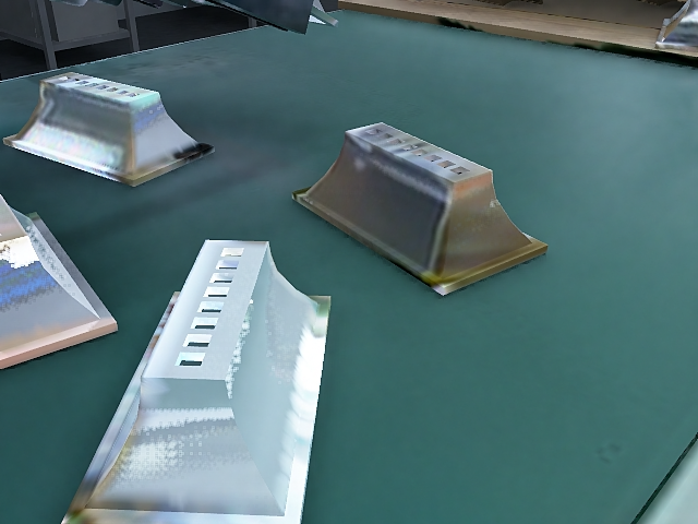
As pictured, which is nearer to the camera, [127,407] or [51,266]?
[127,407]

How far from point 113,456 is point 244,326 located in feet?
0.09

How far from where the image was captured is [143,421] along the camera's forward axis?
10.7 cm

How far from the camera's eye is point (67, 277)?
0.529 feet

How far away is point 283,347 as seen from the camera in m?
0.13

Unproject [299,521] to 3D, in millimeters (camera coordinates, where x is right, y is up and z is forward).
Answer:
(-7, -37, 106)

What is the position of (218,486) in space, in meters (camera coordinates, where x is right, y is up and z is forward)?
(-0.019, -0.033, 0.107)

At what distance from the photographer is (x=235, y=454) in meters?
0.11

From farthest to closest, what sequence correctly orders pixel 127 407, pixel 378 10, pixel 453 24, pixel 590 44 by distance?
pixel 378 10, pixel 453 24, pixel 590 44, pixel 127 407

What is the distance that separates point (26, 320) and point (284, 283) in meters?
0.05

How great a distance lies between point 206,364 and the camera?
0.353 feet

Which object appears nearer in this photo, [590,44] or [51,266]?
[51,266]

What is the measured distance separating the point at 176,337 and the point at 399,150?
89 mm

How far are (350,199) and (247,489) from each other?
10.0 cm

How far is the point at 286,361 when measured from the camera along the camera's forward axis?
0.430 ft

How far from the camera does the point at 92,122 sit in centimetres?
22.8

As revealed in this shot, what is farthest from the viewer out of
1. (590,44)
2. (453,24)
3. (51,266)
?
(453,24)

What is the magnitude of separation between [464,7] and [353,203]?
0.28 meters

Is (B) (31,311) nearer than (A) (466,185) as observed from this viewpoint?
Yes

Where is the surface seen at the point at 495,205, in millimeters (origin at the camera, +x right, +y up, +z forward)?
(35, 13, 175)

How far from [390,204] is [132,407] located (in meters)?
0.08

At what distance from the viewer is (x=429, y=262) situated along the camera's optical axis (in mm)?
169

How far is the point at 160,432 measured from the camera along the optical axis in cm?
10.7
